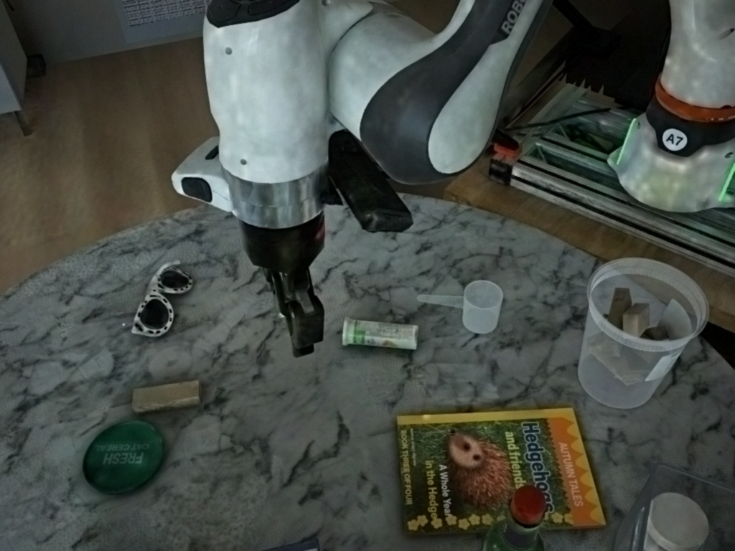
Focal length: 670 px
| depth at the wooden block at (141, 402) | 29.3 inches. |
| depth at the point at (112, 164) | 92.8 inches. |
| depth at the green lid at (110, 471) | 27.5 inches. |
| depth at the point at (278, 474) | 27.4 inches. |
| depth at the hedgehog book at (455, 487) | 26.4 inches. |
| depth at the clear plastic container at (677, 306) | 27.8 inches. |
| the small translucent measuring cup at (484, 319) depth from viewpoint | 31.3 inches. |
